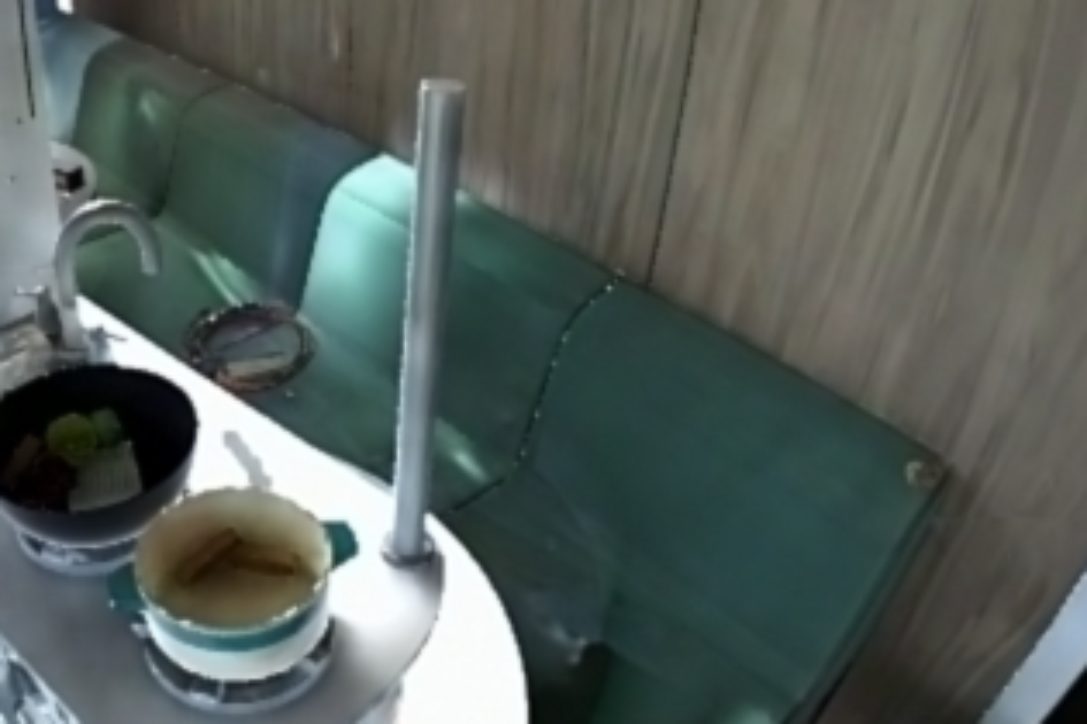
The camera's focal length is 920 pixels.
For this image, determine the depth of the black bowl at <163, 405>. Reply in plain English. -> It's roughly 702 millimetres from the lens.
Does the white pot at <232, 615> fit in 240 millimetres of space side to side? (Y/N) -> Y
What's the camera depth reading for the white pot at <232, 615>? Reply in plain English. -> It's roughly 585 millimetres from the lens.
